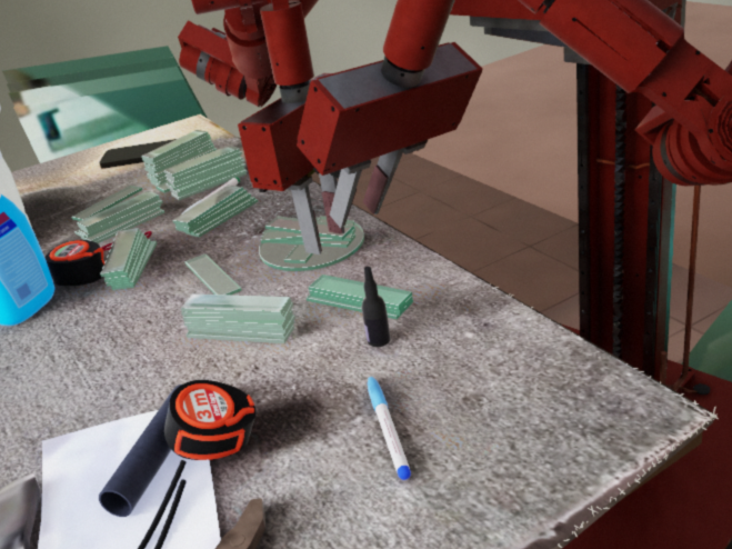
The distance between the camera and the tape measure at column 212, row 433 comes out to 69.7 centimeters.
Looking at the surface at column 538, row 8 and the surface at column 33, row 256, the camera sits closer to the surface at column 538, row 8.
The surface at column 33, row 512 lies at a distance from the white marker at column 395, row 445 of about 31.7 centimeters.
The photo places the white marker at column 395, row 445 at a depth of 69.9 centimeters.
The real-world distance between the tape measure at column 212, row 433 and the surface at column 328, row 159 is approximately 25.5 centimeters.
